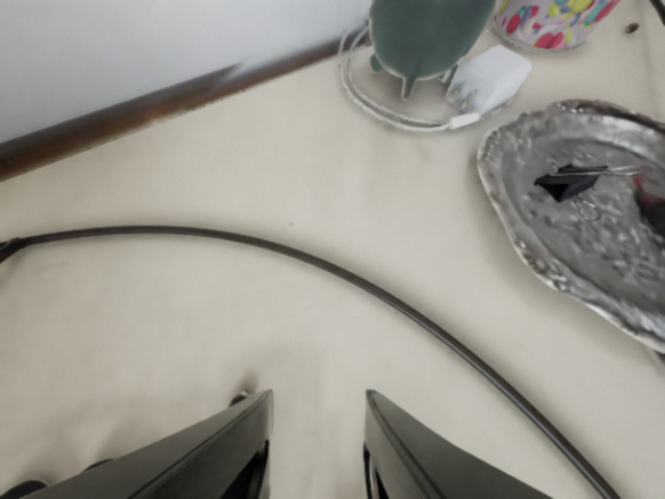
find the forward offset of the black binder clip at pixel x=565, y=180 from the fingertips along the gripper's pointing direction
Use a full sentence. The remaining forward travel before the fingers are even with the black binder clip at pixel x=565, y=180 is 7.5 cm.
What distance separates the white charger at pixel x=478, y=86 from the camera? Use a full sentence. The camera sees the white charger at pixel x=478, y=86 at a depth of 17.0 cm.
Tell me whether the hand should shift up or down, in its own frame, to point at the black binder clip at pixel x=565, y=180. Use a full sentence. In the gripper frame, the vertical direction toward the black binder clip at pixel x=565, y=180 is up.
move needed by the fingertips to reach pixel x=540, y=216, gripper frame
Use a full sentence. The move that takes the tool tip to pixel x=540, y=216, in its own frame, is 14.2 cm right, 7.0 cm up and 7.8 cm forward.
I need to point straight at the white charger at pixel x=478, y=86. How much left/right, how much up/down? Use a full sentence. Along its own axes, the gripper should go toward the white charger at pixel x=478, y=86 by 12.1 cm right and 17.9 cm up.
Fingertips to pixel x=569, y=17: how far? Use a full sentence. The straight-line distance between the gripper tips and pixel x=569, y=17 is 36.2 cm.
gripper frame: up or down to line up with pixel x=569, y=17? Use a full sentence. To aim directly at pixel x=569, y=17, the end effector must shift, in its own frame, up.
